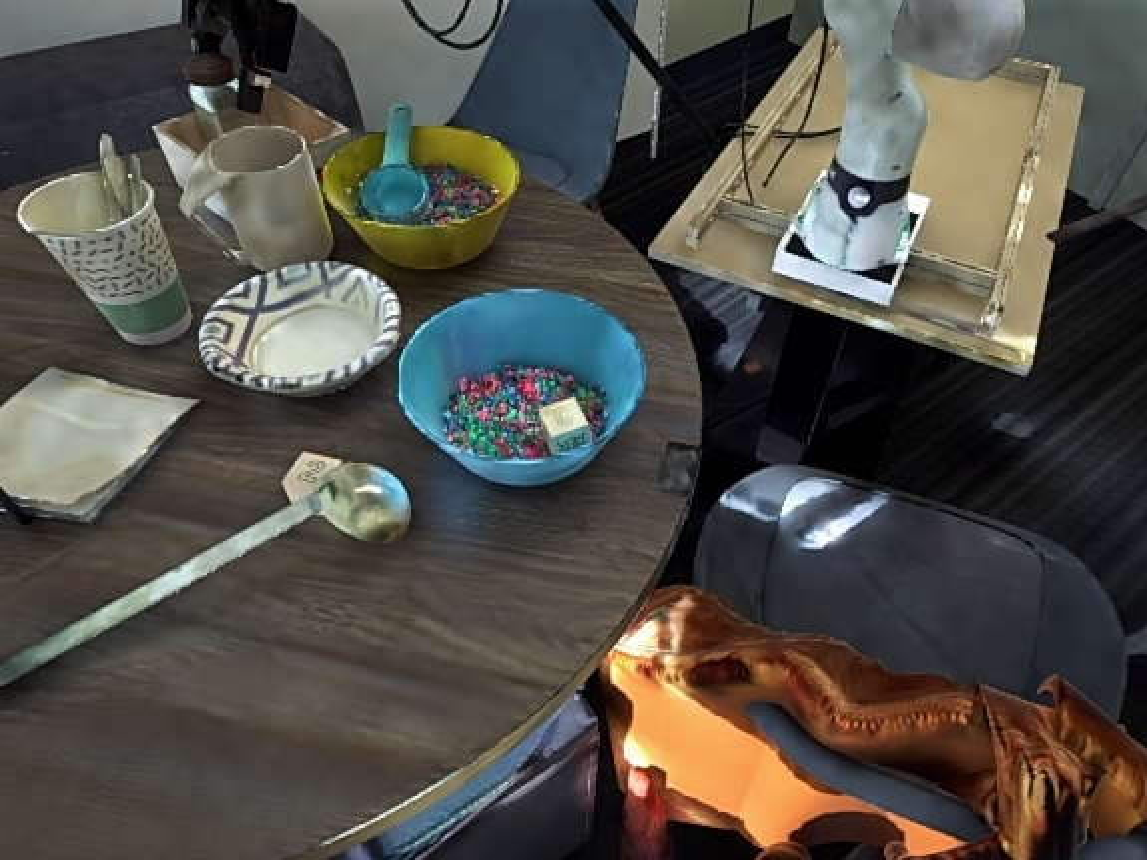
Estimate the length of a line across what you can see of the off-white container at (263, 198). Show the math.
Real size ≈ 10.6 cm
Endpoints: (191, 220), (318, 183)
Size in the image = √((318 - 191)² + (220 - 183)²) = 132 px
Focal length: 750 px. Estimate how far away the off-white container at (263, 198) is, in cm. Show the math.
Distance from the camera = focal length · real size / size in the image = 750 · 10.6 / 132 = 60.2 cm
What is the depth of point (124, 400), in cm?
57.3
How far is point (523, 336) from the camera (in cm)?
60.7
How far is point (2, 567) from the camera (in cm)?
49.1
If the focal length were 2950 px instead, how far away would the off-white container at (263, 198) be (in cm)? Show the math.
Distance from the camera = focal length · real size / size in the image = 2950 · 10.6 / 132 = 236.9 cm
